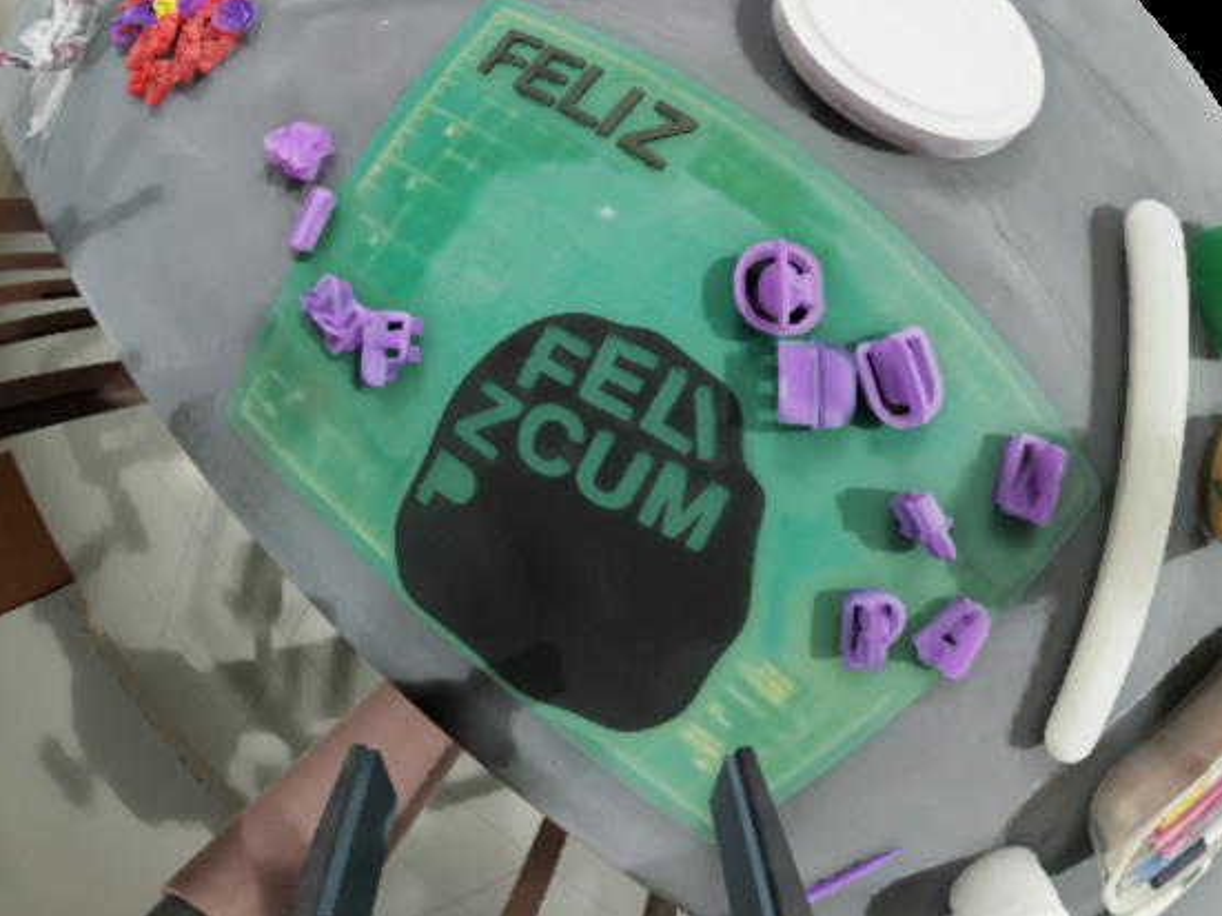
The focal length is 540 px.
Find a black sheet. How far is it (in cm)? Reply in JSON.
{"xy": [564, 579], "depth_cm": 19.0}
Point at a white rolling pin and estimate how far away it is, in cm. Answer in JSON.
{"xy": [1156, 398], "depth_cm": 9.8}
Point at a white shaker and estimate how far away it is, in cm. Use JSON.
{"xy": [1007, 886], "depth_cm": 15.0}
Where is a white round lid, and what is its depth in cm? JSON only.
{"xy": [872, 38], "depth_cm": 9.9}
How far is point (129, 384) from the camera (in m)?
0.414
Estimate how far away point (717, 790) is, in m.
0.114
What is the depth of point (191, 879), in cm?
36.2
